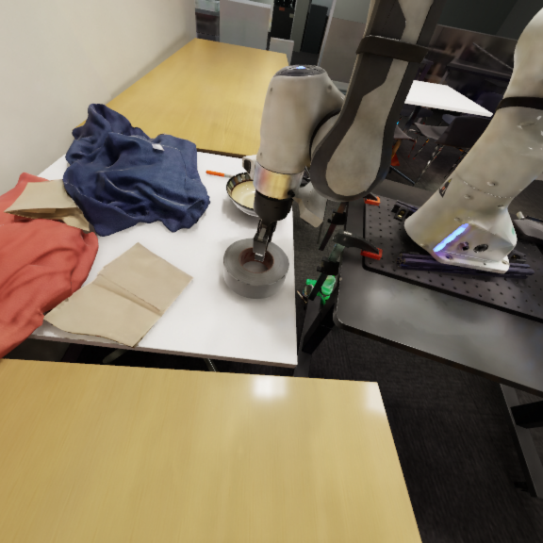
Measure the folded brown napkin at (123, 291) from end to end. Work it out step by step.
Actual size ≈ 21.8 cm
Edge pixels: (86, 335), (155, 254)
Size in pixels = √((155 − 86)² + (335 − 254)²) = 106 px
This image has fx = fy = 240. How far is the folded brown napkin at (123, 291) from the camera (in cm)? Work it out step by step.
Distance from the camera = focal length × actual size ÷ size in pixels = 240 × 21.8 ÷ 106 = 49.4 cm
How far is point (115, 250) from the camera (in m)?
0.572
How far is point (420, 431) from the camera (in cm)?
104.9
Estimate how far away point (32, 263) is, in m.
0.417
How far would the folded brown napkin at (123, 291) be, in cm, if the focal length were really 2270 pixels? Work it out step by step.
Distance from the camera = focal length × actual size ÷ size in pixels = 2270 × 21.8 ÷ 106 = 466.8 cm
